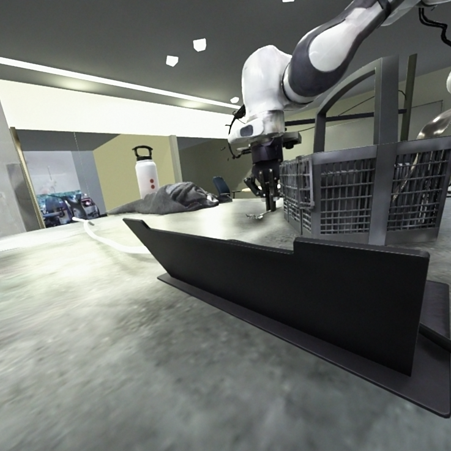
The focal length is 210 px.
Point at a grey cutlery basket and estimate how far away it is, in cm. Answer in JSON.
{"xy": [350, 176], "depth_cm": 30.0}
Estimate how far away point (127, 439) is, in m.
0.095
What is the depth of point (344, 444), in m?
0.084
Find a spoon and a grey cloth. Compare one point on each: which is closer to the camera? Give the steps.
Spoon: pixel (429, 130), depth ≈ 25.8 cm
Grey cloth: pixel (182, 201), depth ≈ 80.9 cm
Compare the depths: 25.8 < 80.9
Closer: spoon
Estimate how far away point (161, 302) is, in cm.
20.2
